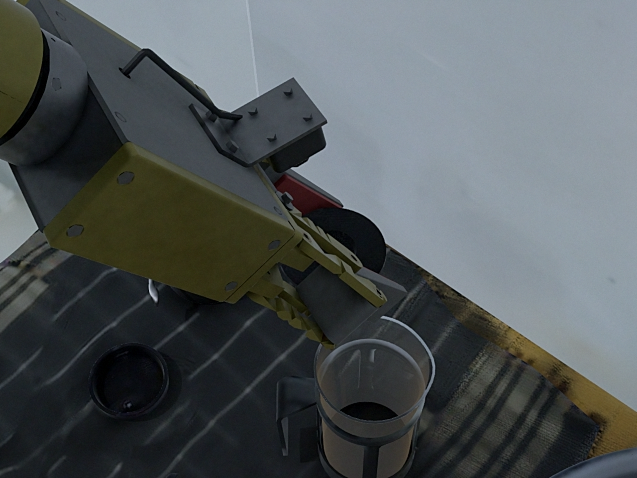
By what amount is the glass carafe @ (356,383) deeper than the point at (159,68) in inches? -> Around 11.6 inches.
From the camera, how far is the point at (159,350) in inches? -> Around 27.9 inches.
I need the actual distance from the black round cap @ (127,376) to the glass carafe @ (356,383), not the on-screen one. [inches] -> Around 7.3 inches.
